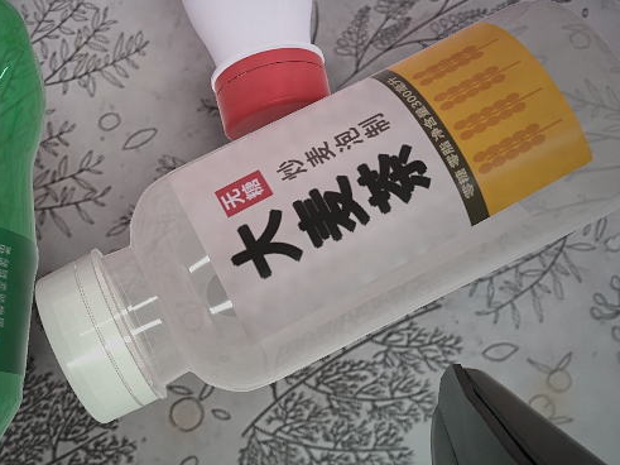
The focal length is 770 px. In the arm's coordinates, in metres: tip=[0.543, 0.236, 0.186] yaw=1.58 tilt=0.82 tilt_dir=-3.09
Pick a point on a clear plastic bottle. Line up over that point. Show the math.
Clear plastic bottle: pixel (288, 272)
Spot straight below the gripper: (229, 435)
Offset right in the image ~ 0.015 m
Offset up in the image ~ 0.033 m
Image right, in the arm's axes = (cos(yaw), sin(yaw)) = (cos(1.58), sin(1.58)) = (-0.009, 1.000)
Image up, in the arm's axes = (-sin(yaw), cos(yaw)) = (-1.000, -0.009)
Move = offset right * image right + offset up * image up = 0.015 * (-0.009, 1.000) + 0.033 * (-1.000, -0.009) = (-0.033, 0.015) m
Goal = tip + move = (0.543, 0.236) + (-0.033, 0.015) = (0.510, 0.251) m
Distance to move = sqrt((-0.033)**2 + 0.015**2) = 0.036 m
Already lined up (within 0.02 m)? 0.036 >= 0.02, so no
